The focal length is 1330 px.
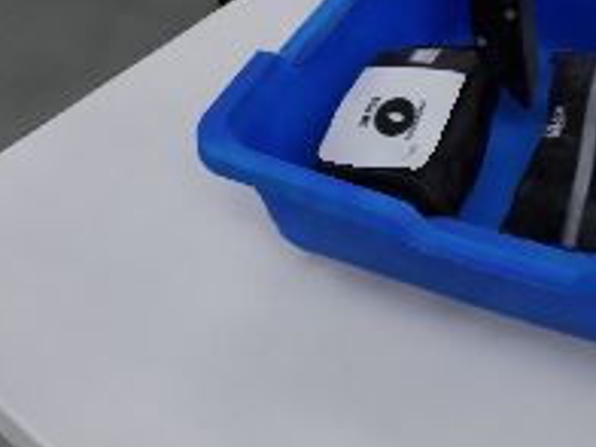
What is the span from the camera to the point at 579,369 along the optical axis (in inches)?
22.31

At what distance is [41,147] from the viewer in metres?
0.740

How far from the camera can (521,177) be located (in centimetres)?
65.4

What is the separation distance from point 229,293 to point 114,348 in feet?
0.190

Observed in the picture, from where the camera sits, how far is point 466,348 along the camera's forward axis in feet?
1.926

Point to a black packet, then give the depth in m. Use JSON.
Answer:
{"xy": [582, 174], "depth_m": 0.616}

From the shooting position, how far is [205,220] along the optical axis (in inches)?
26.63

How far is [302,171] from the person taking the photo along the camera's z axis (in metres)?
0.570

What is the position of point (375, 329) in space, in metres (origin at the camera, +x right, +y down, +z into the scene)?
(0.035, 0.048, 0.605)

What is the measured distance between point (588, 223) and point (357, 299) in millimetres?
114

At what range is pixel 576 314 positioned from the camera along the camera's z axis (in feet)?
1.806

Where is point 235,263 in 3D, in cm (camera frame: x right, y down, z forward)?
(-2.9, 1.9, 65.1)

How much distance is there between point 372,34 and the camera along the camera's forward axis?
690mm
